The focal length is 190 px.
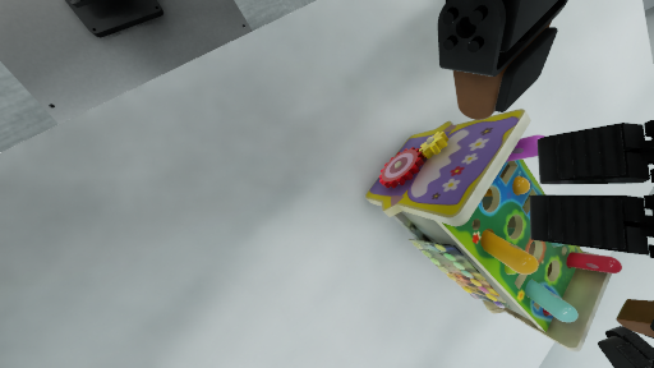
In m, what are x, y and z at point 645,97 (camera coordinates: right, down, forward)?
(0.887, -0.240, 0.537)

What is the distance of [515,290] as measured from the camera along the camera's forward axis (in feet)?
0.654

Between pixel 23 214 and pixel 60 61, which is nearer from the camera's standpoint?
pixel 23 214

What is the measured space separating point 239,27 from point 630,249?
2.581 ft

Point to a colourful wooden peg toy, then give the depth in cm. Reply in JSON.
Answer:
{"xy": [465, 174], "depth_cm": 15.8}

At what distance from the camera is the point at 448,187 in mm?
162

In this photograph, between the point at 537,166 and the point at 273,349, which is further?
the point at 537,166

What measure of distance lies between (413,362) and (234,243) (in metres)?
0.341

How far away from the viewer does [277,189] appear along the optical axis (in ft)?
0.749

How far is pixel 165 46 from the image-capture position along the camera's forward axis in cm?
51.4

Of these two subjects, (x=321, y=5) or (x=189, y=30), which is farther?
(x=189, y=30)

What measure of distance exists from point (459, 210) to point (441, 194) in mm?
25

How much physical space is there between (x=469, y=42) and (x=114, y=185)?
275mm

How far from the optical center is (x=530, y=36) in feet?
0.213

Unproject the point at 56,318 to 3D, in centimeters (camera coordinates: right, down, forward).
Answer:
(-24.1, 12.0, 17.2)

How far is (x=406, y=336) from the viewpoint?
11.95 inches

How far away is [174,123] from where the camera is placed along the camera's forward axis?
0.632ft

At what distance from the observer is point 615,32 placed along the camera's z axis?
1.523 ft
